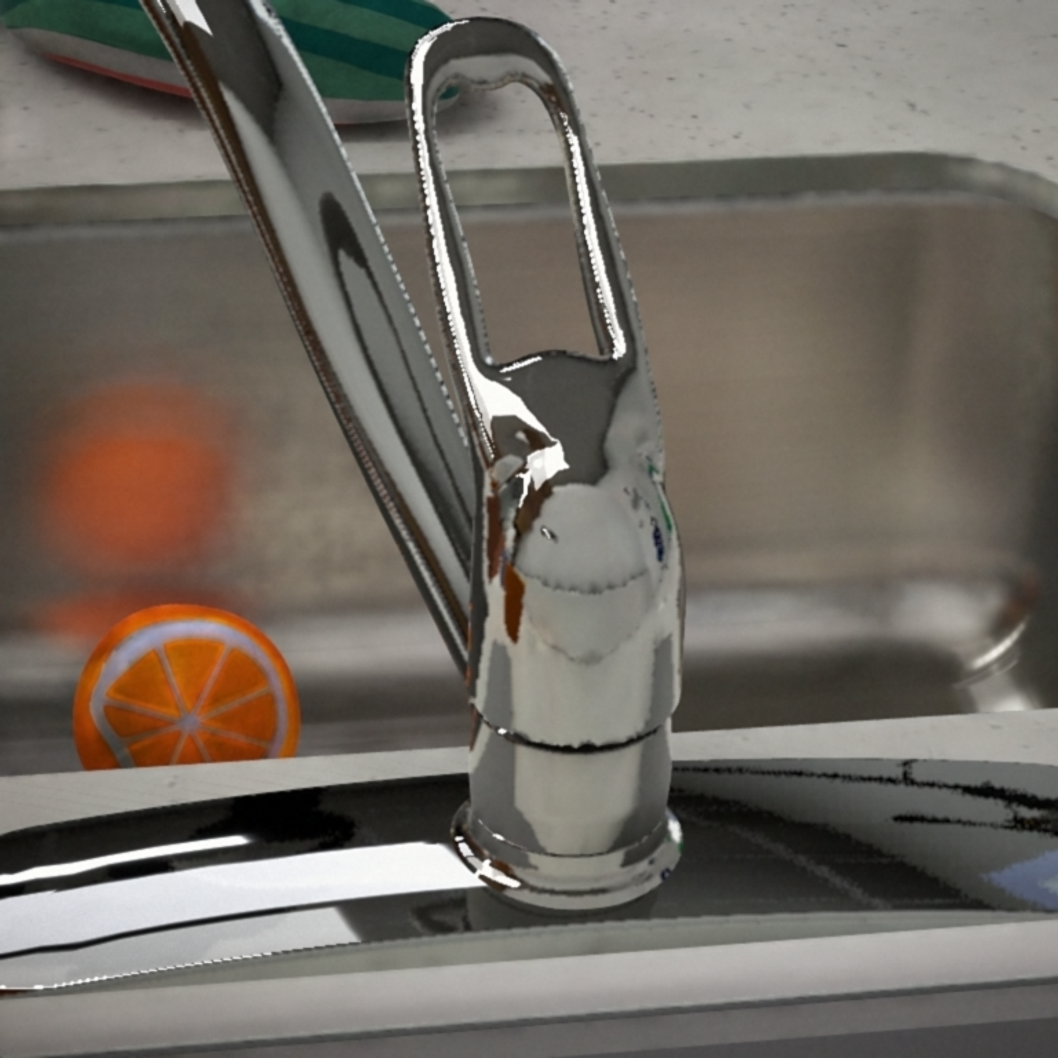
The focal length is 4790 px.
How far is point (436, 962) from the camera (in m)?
0.900
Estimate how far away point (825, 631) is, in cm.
130.1
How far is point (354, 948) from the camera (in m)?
0.895
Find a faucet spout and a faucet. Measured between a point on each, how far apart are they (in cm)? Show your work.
Faucet spout: pixel (386, 391), depth: about 94.0 cm
Faucet: pixel (598, 677), depth: about 88.4 cm
Offset across the image: about 6.9 cm
Depth offset = 94.0 - 88.4 = 5.6 cm
Distance = sqrt(offset across the image^2 + depth offset^2) = sqrt(6.9^2 + 5.6^2) = 8.9 cm
